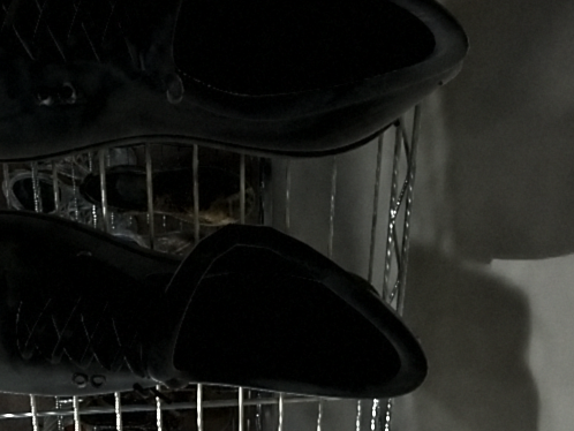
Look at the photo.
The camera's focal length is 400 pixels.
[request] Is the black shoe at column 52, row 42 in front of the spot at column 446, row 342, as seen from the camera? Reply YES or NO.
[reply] YES
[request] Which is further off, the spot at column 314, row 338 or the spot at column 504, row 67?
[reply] The spot at column 504, row 67
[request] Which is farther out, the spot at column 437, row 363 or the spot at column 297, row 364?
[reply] The spot at column 437, row 363
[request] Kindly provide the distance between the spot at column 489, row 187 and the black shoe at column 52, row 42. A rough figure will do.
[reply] 27 centimetres
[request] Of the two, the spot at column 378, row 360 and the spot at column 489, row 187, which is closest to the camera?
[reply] The spot at column 378, row 360
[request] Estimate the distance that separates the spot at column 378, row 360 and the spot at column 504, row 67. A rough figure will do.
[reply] 19 centimetres
